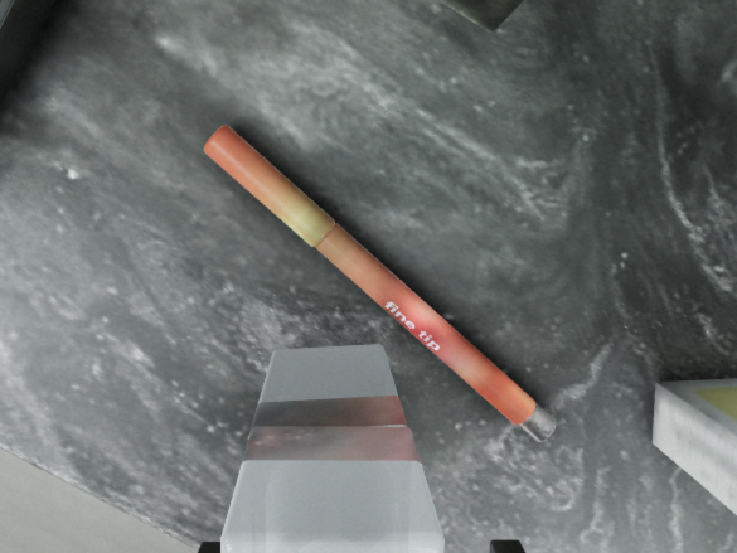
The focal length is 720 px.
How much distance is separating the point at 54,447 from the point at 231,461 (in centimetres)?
7.3

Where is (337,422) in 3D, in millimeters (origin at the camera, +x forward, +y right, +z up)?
(206, -9, -42)

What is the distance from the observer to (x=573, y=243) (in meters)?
0.29

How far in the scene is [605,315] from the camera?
0.975ft

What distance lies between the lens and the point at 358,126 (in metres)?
0.28

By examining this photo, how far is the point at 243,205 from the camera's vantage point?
0.925 ft

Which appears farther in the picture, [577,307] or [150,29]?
[577,307]

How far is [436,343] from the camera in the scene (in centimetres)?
28.2

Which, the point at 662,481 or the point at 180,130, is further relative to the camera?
the point at 662,481

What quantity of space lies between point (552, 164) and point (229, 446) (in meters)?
0.17

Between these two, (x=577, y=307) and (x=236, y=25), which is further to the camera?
(x=577, y=307)

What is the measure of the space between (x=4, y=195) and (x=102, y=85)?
0.191ft

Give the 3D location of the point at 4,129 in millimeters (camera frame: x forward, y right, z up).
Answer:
(272, -140, 57)

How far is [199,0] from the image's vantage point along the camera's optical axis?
0.883ft

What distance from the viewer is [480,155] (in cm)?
28.4

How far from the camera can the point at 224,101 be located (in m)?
0.28

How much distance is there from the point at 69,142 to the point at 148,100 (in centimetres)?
3.5
